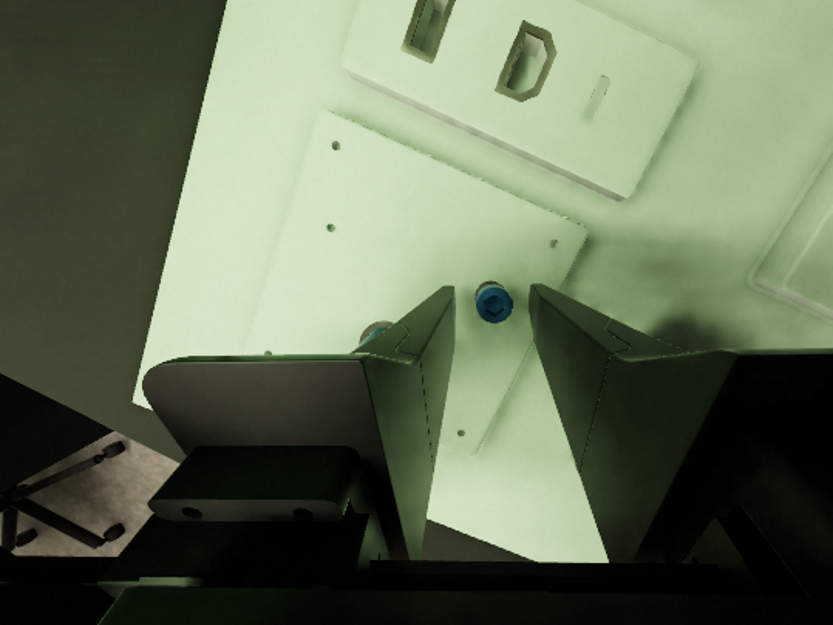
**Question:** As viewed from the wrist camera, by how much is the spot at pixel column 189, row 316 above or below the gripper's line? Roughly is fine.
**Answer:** down by 2 cm

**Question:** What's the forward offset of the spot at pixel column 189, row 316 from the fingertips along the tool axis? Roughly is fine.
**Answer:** 2 cm

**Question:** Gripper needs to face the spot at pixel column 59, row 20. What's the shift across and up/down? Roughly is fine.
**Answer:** left by 18 cm, up by 9 cm

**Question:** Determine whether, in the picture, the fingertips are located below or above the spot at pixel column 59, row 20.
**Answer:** below

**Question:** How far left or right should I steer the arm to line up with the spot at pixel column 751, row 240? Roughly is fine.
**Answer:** right by 11 cm

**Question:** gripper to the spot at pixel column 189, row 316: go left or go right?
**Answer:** left

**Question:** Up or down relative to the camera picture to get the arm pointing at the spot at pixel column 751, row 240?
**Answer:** up

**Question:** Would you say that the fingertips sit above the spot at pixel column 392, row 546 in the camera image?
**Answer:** yes

